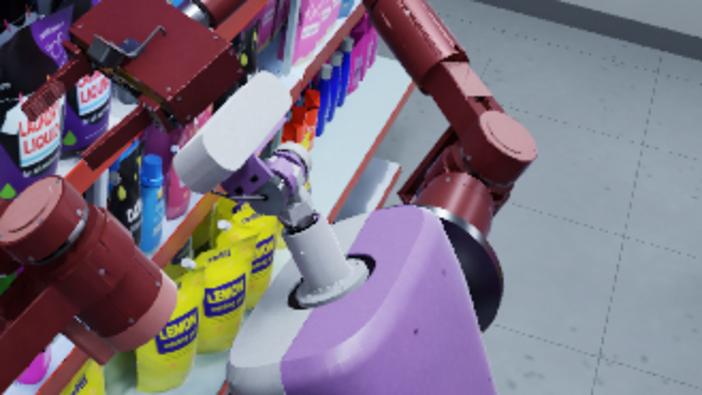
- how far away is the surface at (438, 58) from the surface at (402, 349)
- 0.514 meters
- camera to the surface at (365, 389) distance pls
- 0.982 meters
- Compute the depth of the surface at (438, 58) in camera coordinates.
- 1.429 meters
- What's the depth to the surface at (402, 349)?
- 1.012 meters
